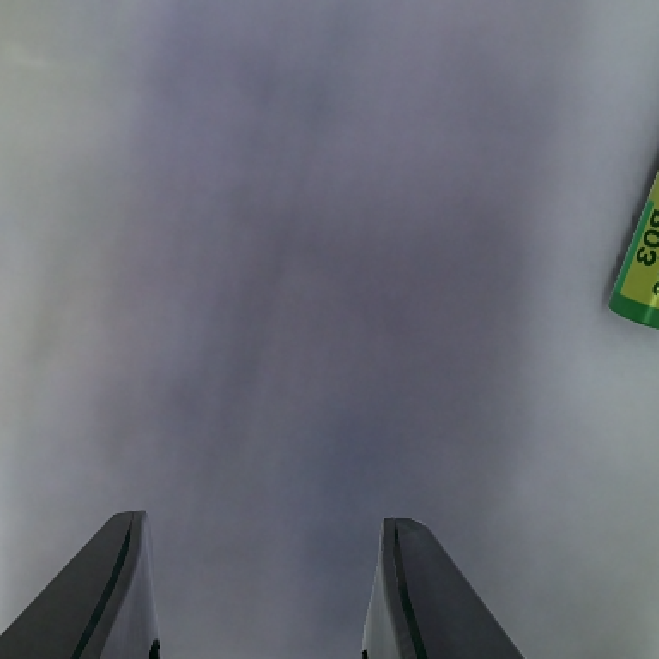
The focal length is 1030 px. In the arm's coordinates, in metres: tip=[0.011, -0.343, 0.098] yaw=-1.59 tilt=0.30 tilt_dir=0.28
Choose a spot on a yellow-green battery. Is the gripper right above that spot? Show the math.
Yellow-green battery: at (654, 287)
Going straight down, the gripper lands at: (307, 374)
Offset right in the image ≈ 0.049 m
Offset up in the image ≈ 0.018 m
Image right, in the arm's axes = (cos(yaw), sin(yaw)) = (cos(-1.59), sin(-1.59)) = (-0.019, -1.000)
Image up, in the arm's axes = (-sin(yaw), cos(yaw)) = (1.000, -0.019)
Move = offset right · image right + offset up · image up = 0.049 · (-0.019, -1.000) + 0.018 · (1.000, -0.019) = (0.017, -0.049) m
New position = tip + move = (0.011, -0.343) + (0.017, -0.049) = (0.028, -0.392) m
Length of the move = √(0.017² + (-0.049)²) = 0.052 m
Lined up (within 0.02 m)? 0.052 ≥ 0.02, so no
